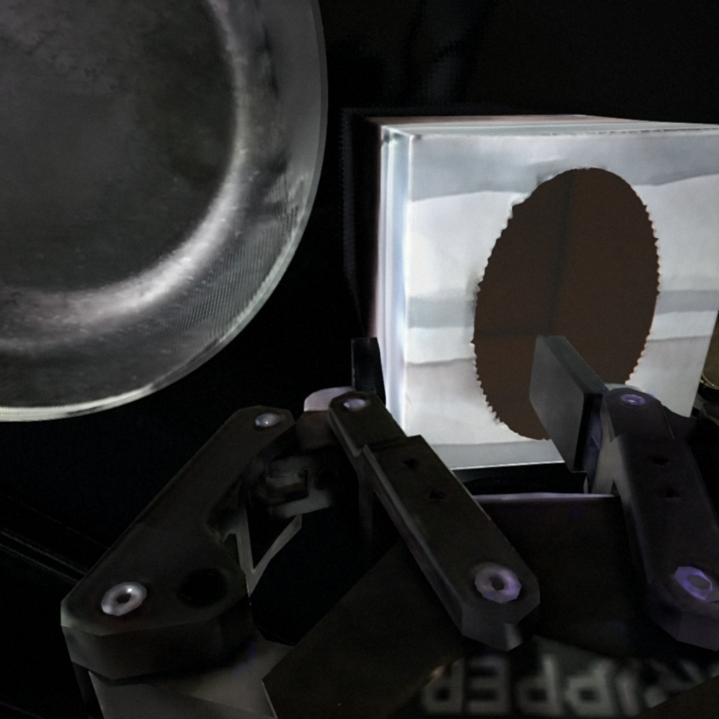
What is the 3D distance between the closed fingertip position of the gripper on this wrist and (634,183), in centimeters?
8.1

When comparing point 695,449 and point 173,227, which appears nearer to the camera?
point 695,449

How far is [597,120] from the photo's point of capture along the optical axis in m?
0.246

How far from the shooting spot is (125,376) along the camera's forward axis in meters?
0.262

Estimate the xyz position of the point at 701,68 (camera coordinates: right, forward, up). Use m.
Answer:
(0.172, 0.293, 0.146)

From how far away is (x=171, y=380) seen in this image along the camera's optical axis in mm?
251

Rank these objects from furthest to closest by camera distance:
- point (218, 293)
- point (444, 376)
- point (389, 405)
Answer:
1. point (218, 293)
2. point (389, 405)
3. point (444, 376)

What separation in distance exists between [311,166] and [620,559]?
18.1cm

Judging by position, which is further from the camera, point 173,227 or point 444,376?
point 173,227

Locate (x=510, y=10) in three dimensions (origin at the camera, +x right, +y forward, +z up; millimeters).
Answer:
(71, 273, 163)

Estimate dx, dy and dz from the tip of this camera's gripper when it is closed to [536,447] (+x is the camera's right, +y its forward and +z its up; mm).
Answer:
(39, 49, -33)

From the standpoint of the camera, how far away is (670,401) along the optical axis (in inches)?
8.58

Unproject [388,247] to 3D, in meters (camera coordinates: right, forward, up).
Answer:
(0.011, 0.225, 0.043)

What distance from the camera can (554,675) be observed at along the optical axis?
0.218 ft

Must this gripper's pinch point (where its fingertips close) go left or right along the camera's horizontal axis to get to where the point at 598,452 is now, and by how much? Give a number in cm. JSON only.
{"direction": "right", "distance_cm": 2.8}

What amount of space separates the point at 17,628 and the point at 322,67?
0.345m

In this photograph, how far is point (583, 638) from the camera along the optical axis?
7.4 cm

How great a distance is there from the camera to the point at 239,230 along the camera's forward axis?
275 millimetres

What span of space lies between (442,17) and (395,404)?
0.603 feet

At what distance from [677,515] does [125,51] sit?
26.9 cm

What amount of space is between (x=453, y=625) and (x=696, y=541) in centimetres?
3.6

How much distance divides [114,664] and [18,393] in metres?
0.222

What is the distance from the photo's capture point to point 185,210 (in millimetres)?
281

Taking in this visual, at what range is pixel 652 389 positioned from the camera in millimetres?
215

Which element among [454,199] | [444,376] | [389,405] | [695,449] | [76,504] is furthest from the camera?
[76,504]

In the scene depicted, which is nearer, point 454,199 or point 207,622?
point 207,622

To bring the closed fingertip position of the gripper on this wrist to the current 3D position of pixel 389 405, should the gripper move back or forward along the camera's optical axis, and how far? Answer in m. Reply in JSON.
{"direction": "forward", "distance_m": 0.072}
